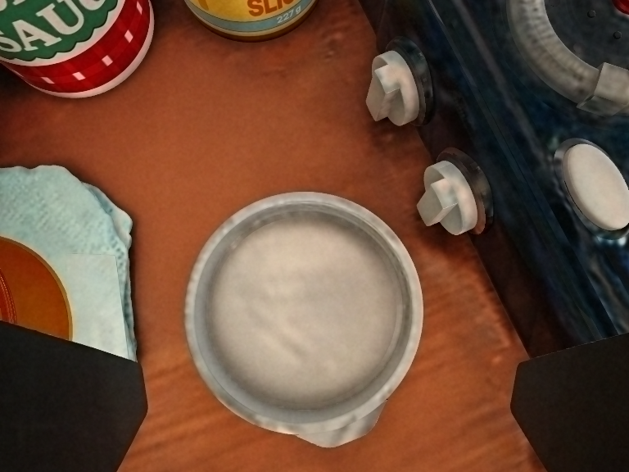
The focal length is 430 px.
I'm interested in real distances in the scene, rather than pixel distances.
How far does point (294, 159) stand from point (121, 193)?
7.5 centimetres

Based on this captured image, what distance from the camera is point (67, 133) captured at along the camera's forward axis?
188 millimetres

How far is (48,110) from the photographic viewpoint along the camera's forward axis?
0.190 m

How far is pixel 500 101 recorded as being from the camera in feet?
0.472

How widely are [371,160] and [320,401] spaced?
10.3 cm

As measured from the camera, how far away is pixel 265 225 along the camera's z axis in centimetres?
13.5

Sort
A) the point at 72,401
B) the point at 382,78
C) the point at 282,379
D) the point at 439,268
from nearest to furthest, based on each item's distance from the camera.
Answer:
the point at 72,401 < the point at 282,379 < the point at 382,78 < the point at 439,268

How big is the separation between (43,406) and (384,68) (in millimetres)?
146

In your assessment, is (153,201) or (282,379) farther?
(153,201)

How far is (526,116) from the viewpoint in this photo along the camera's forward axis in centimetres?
14.5

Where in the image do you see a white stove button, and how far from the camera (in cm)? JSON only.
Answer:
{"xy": [607, 208], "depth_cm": 13.6}

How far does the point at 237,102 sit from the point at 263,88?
1.3 cm

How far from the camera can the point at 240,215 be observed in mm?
125

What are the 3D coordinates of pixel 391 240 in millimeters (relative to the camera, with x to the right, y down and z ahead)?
(22, 1, 123)

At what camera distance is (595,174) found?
0.138 m

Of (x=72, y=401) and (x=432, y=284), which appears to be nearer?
(x=72, y=401)

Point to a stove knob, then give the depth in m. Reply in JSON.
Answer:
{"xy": [399, 102], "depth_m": 0.165}

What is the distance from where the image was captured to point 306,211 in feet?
0.444

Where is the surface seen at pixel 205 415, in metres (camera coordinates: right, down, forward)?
(-0.043, 0.071, 0.171)
